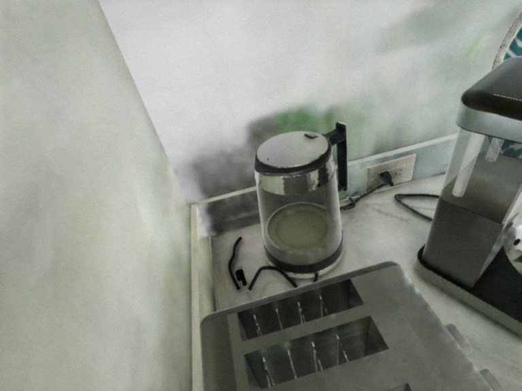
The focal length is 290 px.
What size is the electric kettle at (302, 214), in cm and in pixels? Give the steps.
Physical size ≈ 26.7 cm
Edges: (300, 131), (304, 273)
Size in the image = √((304 - 300)² + (273 - 131)²) = 142 px
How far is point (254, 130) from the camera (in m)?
0.582
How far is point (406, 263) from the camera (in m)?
0.565
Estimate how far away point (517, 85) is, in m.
0.331
